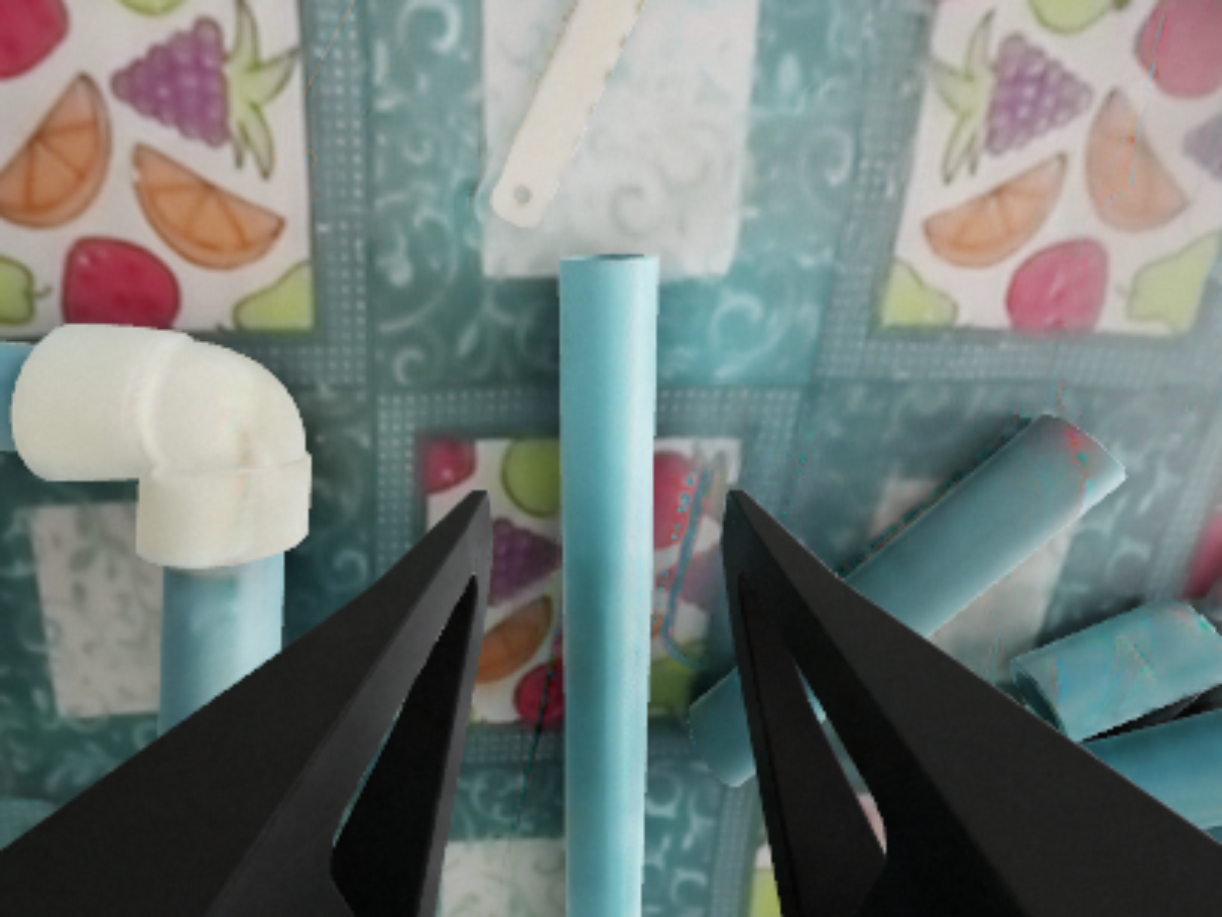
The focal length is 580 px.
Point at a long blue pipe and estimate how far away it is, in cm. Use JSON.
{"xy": [624, 391], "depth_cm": 11.8}
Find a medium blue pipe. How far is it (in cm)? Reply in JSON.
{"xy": [1032, 482], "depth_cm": 13.0}
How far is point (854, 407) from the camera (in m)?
0.14
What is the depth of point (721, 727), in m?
0.14
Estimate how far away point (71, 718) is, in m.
0.15
